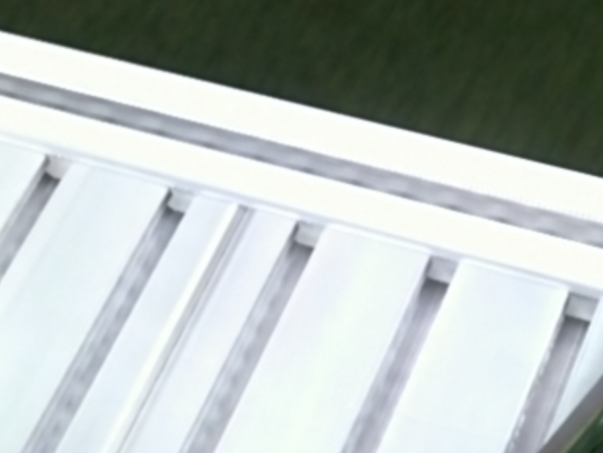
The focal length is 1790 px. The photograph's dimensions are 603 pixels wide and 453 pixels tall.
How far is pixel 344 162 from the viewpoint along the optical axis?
515 mm

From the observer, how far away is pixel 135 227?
50.9 cm

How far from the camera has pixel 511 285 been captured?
0.479 meters

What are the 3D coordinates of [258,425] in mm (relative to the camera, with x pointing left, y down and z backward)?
(11, 52, -465)

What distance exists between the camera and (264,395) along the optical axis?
1.543ft

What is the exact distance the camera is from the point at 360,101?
1.608 meters

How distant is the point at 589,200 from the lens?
19.33 inches

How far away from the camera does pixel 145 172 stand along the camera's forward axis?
0.520 meters

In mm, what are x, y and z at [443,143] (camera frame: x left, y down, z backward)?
(-41, -23, -510)

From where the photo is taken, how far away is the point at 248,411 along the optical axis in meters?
0.468

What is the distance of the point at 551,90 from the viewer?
1583mm
